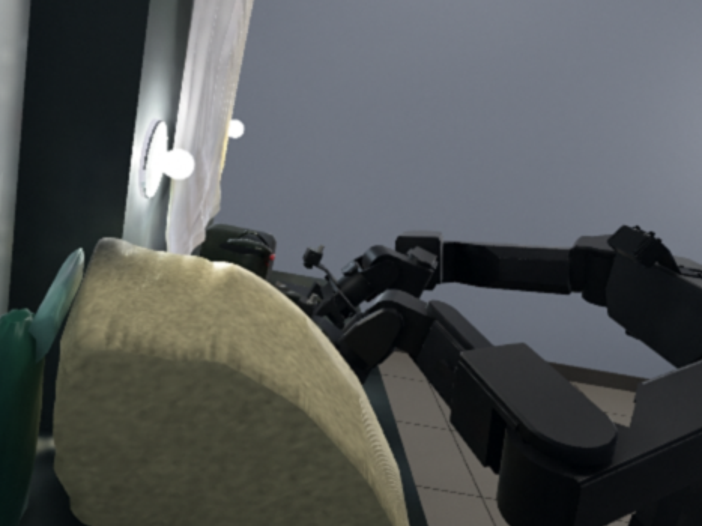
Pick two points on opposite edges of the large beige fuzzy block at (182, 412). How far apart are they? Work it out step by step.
Physical size ≈ 35.2 cm
Endpoints: (58, 363), (404, 500)
Size in the image = √((404 − 58)² + (500 − 363)²) = 372 px
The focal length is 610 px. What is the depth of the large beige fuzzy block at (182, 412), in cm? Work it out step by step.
Depth = focal length × physical size / size in the image = 610 × 35.2 / 372 = 57.7 cm
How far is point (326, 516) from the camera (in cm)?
53.5
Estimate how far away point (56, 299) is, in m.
0.587
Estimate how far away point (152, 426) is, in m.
0.522
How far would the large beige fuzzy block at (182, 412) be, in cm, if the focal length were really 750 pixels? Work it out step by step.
Depth = focal length × physical size / size in the image = 750 × 35.2 / 372 = 71.0 cm
